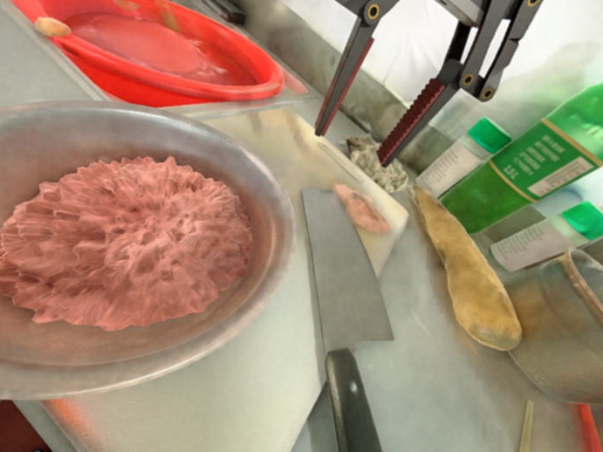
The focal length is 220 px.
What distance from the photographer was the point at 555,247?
352 millimetres

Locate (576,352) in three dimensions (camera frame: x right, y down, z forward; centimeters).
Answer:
(30.5, 14.1, 23.0)

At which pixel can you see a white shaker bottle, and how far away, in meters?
(469,153), 0.376 meters

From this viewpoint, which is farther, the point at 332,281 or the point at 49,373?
the point at 332,281

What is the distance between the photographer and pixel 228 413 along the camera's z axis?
0.443 feet

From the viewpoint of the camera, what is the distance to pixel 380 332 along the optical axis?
0.664 feet

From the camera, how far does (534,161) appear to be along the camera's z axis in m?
0.312

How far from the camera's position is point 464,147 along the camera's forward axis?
0.380 m

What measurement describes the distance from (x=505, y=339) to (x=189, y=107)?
1.616 feet

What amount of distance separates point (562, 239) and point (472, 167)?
0.180 m

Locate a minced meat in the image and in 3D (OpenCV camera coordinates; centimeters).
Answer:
(194, 236), at (-6.9, 0.7, 14.7)

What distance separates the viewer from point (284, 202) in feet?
0.576

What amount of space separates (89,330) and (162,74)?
12.74 inches

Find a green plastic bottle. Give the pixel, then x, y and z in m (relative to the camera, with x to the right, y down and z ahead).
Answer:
[481,197], at (0.316, -0.049, 0.372)

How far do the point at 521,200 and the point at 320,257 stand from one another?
367 millimetres

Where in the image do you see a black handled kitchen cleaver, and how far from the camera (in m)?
(343, 302), 0.203 m

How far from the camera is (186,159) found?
0.200 meters

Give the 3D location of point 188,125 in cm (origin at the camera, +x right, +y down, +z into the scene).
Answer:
(-9.1, -8.2, 18.4)

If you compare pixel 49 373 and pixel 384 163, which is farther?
pixel 384 163

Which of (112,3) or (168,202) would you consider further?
(112,3)

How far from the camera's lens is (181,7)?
50.7 centimetres
